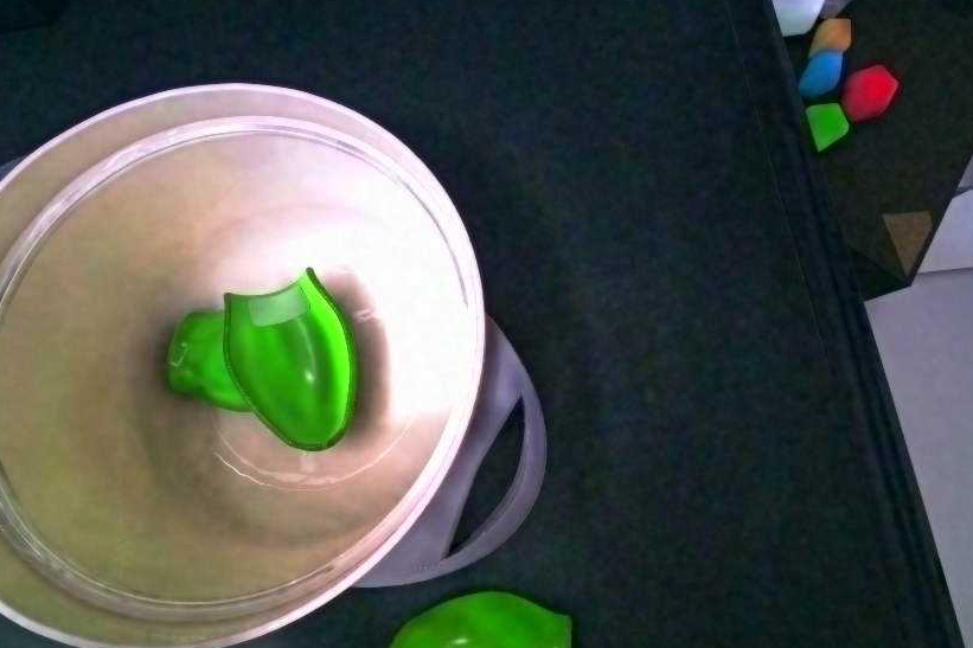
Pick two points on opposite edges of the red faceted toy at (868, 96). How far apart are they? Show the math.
Physical size ≈ 3.0 cm
Edges: (860, 71), (875, 115)
Size in pixels = √((875 - 860)² + (115 - 71)²) = 46 px
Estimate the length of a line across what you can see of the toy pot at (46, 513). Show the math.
Physical size ≈ 11.8 cm
Edges: (111, 107), (283, 625)
Size in pixels = √((283 - 111)² + (625 - 107)²) = 546 px
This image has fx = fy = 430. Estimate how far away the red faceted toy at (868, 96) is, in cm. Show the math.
Distance from the camera = focal length × physical size / size in pixels = 430 × 3.0 / 46 = 28.0 cm
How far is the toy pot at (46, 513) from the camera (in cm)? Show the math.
Distance from the camera = focal length × physical size / size in pixels = 430 × 11.8 / 546 = 9.3 cm
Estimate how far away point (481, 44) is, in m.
0.173
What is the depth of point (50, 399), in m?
0.105
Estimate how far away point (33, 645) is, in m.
0.127
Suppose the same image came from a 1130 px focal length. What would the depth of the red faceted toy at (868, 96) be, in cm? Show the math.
Distance from the camera = focal length × physical size / size in pixels = 1130 × 3.0 / 46 = 73.7 cm
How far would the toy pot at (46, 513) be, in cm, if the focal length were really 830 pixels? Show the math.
Distance from the camera = focal length × physical size / size in pixels = 830 × 11.8 / 546 = 17.9 cm
